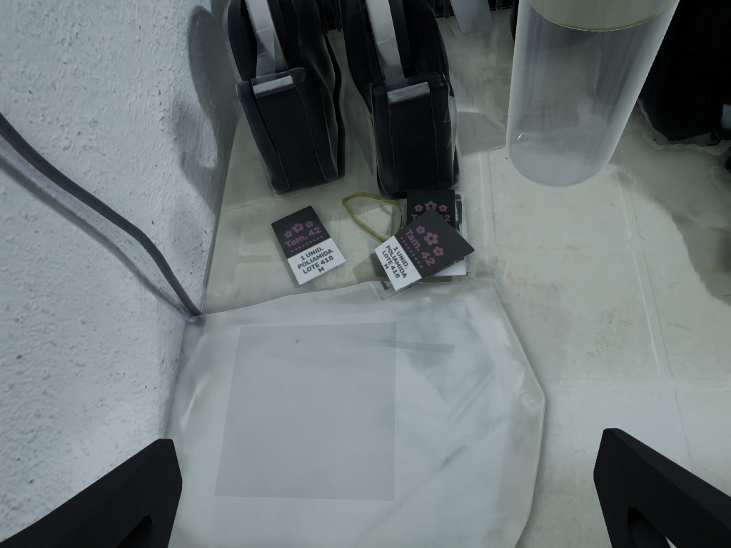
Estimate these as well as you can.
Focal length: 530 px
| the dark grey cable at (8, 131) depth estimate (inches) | 9.2 |
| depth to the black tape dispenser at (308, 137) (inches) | 16.5 |
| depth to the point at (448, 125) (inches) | 14.8 |
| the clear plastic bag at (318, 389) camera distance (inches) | 14.5 |
